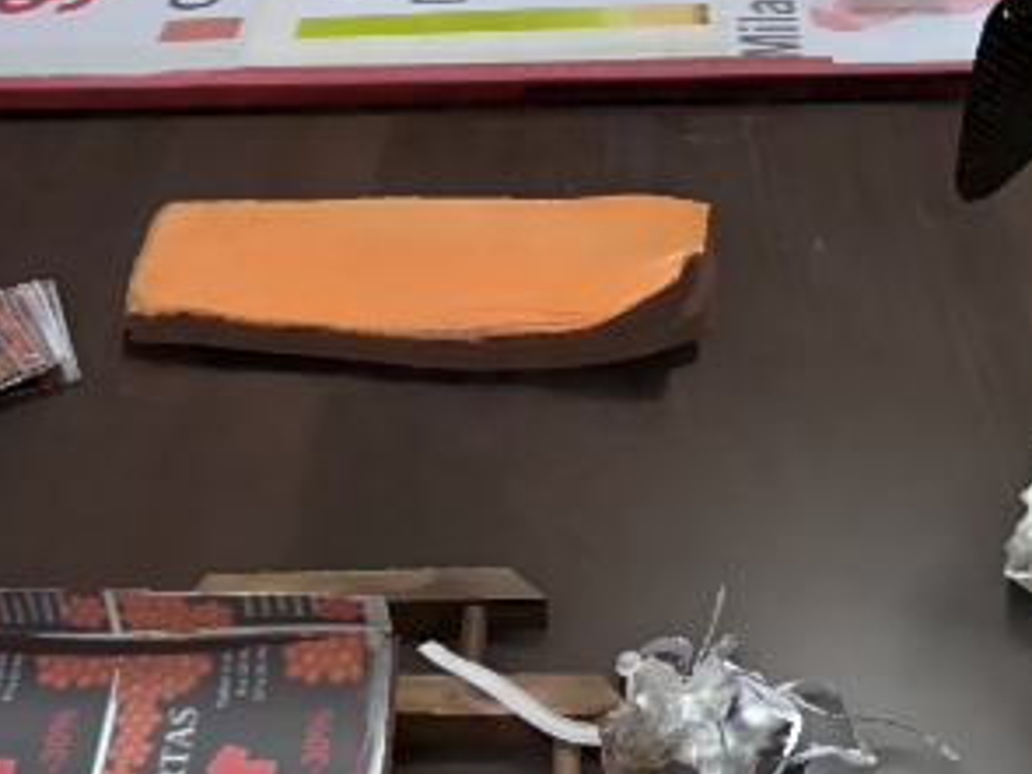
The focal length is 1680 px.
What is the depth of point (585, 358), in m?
0.642
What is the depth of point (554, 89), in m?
0.810
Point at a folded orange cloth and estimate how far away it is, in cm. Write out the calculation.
Location: (620, 281)
Endpoints: (129, 287), (716, 282)
Size in pixels = √((716 − 129)² + (287 − 282)²) = 587 px
True size ≈ 23.3 cm
Distance = focal length × true size ÷ size in pixels = 1680 × 23.3 ÷ 587 = 66.7 cm
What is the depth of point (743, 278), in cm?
68.1
